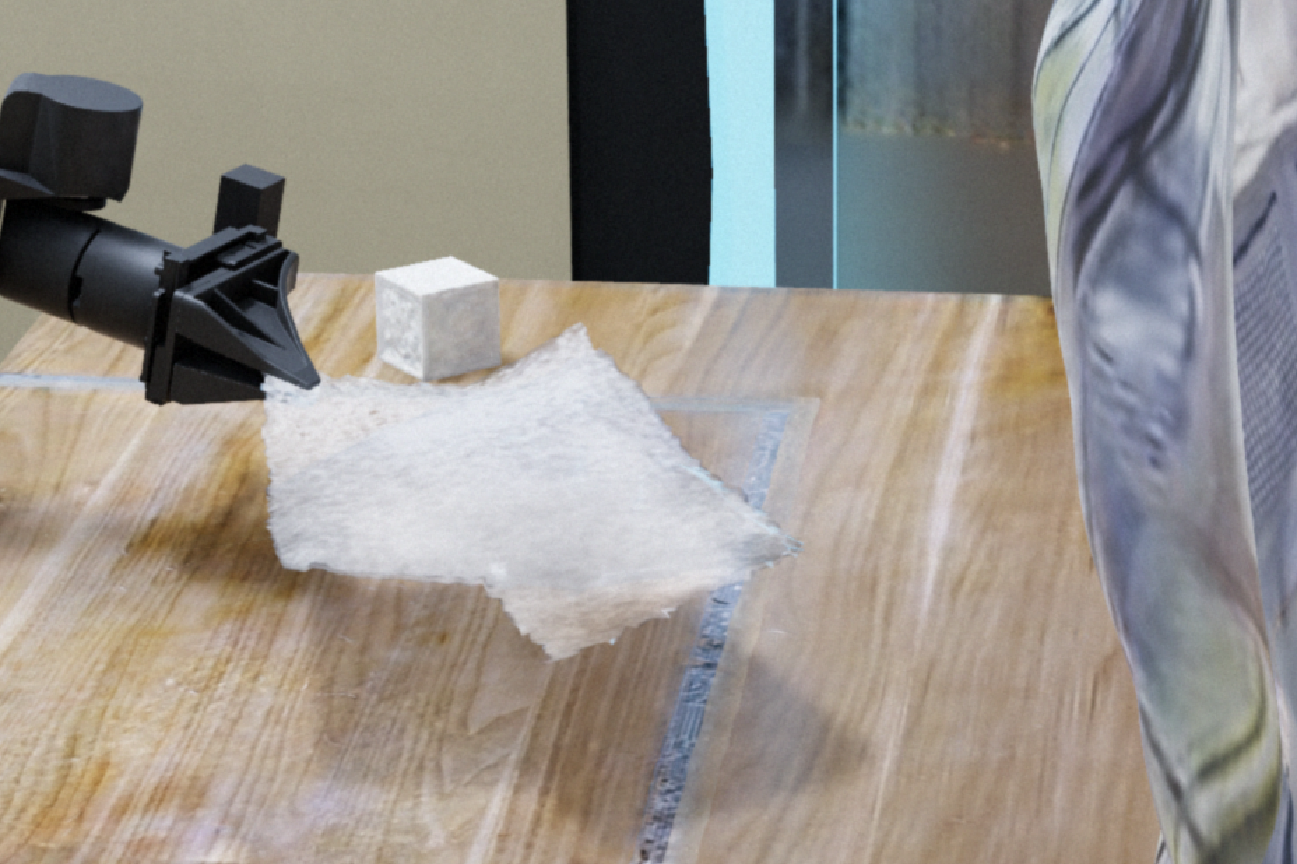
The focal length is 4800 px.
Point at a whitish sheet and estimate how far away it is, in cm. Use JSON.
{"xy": [463, 484], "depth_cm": 227.3}
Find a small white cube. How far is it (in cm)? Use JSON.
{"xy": [450, 311], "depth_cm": 273.8}
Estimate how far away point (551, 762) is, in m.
2.228
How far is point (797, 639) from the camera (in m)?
2.365
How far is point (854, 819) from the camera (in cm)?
216.2
